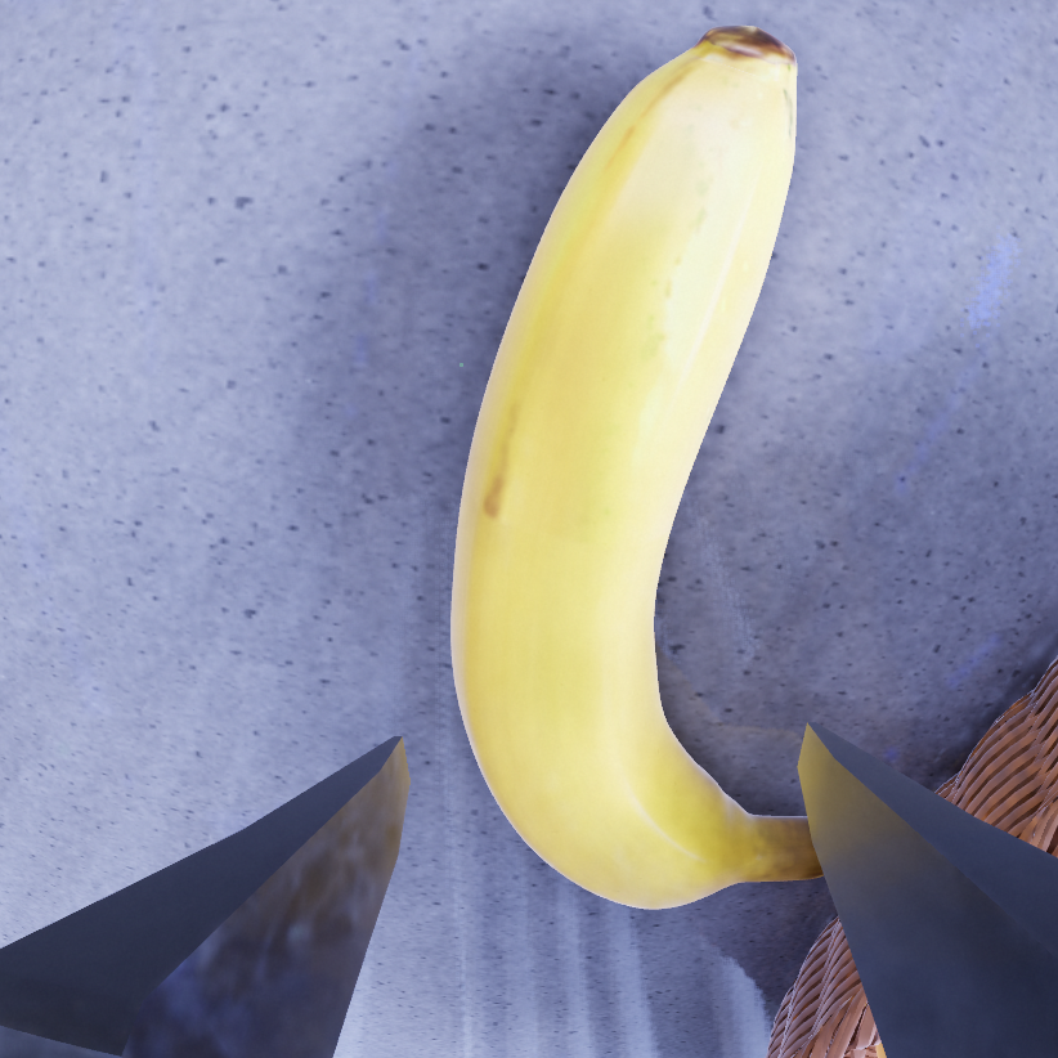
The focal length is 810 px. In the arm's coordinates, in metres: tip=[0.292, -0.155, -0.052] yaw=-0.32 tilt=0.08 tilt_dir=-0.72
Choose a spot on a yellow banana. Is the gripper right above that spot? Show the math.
Yellow banana: pixel (657, 258)
Going straight down, the gripper lands at: (594, 681)
Error right in the image: about 0.009 m
Error up in the image: about 0.075 m
Image right, in the arm's axes = (cos(yaw), sin(yaw)) = (cos(-0.32), sin(-0.32)) = (0.949, -0.315)
Image up, in the arm's axes = (-sin(yaw), cos(yaw)) = (0.315, 0.949)
Move = error right * image right + error up * image up = 0.009 * (0.949, -0.315) + 0.075 * (0.315, 0.949) = (0.032, 0.068) m
New position = tip + move = (0.292, -0.155) + (0.032, 0.068) = (0.324, -0.087) m
Distance to move = sqrt(0.032^2 + 0.068^2) = 0.075 m
Lined up (within 0.02 m)? 0.075 >= 0.02, so no
